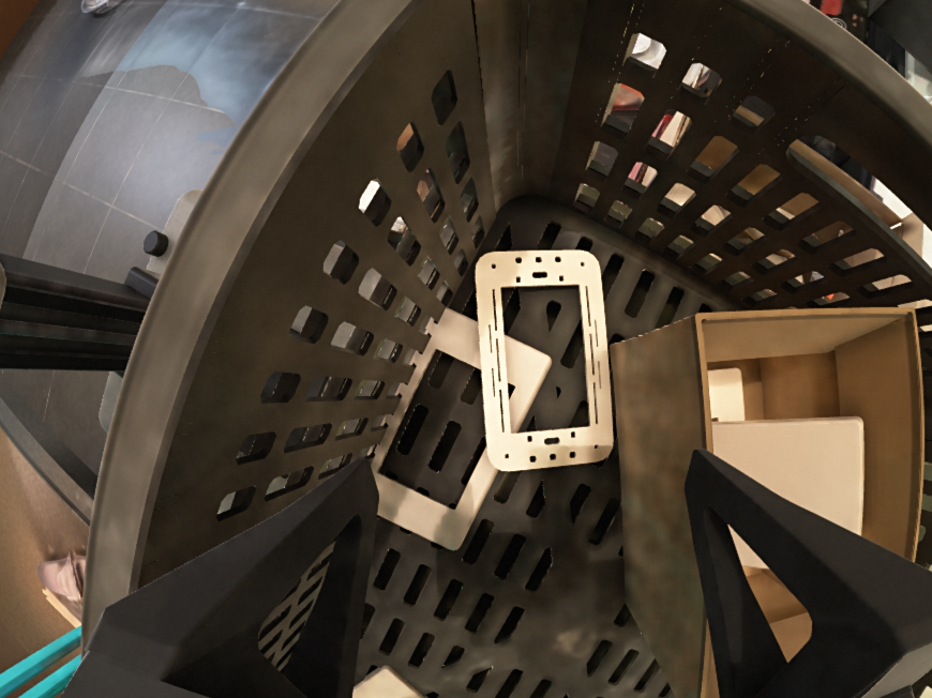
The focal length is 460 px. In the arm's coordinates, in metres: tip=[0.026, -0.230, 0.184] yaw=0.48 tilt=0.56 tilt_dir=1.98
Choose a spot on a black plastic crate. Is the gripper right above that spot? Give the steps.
Black plastic crate: at (539, 105)
Spot straight below the gripper: (517, 426)
Gap right in the image ≈ 0.010 m
Gap up in the image ≈ 0.132 m
Image right, in the arm's axes = (cos(yaw), sin(yaw)) = (cos(0.48), sin(0.48)) = (0.887, 0.462)
Image up, in the arm's axes = (-sin(yaw), cos(yaw)) = (-0.462, 0.887)
Move = gap right × image right + gap up × image up = 0.010 × (0.887, 0.462) + 0.132 × (-0.462, 0.887) = (-0.052, 0.122) m
Goal = tip + move = (0.026, -0.230) + (-0.052, 0.122) = (-0.026, -0.108) m
Length of the move = √((-0.052)² + 0.122²) = 0.133 m
Lined up (within 0.02 m)? 0.133 ≥ 0.02, so no
